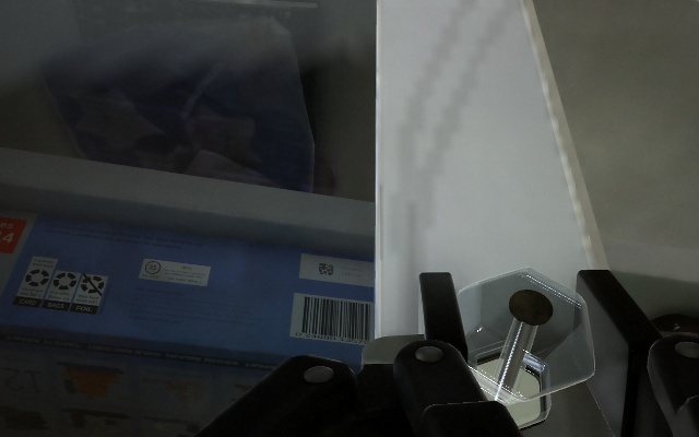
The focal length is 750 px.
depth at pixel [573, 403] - 0.17 metres.
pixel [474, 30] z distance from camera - 0.28 metres.
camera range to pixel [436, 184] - 0.22 metres.
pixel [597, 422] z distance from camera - 0.17 metres.
